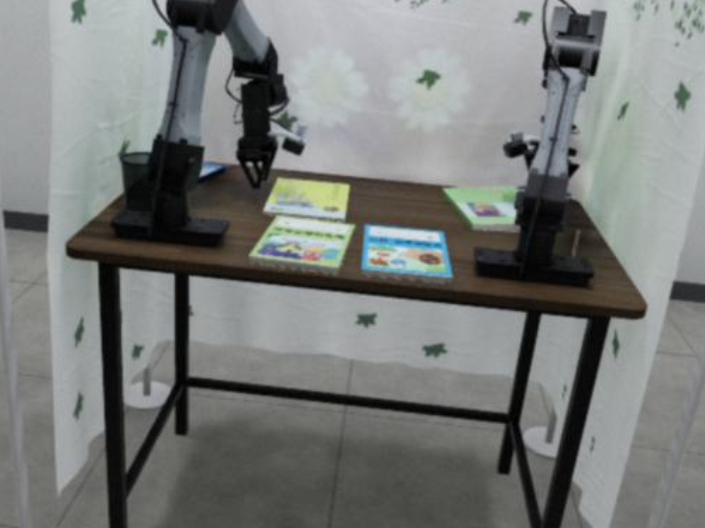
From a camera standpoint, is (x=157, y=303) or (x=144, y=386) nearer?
(x=157, y=303)

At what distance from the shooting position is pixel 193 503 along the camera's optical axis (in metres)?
1.816

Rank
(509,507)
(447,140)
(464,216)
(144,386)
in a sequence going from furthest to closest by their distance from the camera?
(144,386), (509,507), (447,140), (464,216)

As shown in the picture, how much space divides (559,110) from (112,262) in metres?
0.798

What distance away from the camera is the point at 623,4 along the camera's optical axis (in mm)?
1461

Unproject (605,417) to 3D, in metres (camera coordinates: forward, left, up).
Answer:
(1.455, -0.473, -0.287)

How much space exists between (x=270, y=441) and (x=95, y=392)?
60.7 cm

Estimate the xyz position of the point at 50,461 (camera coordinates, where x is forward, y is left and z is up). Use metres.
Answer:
(1.907, 0.754, -0.492)

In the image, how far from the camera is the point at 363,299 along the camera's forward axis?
1953 millimetres

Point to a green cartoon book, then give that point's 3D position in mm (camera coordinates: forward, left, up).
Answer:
(292, 234), at (1398, 109, 54)

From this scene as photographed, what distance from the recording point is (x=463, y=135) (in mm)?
1747

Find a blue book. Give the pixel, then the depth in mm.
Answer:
(378, 256), 1336 mm

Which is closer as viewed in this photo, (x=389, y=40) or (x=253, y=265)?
(x=253, y=265)

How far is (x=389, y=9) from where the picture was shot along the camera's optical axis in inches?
63.74

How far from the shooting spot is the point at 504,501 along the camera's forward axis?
192.5 cm

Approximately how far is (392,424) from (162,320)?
70.7cm

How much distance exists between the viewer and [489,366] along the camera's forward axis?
2009 mm

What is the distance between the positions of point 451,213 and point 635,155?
1.284ft

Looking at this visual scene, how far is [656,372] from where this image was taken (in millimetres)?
2608
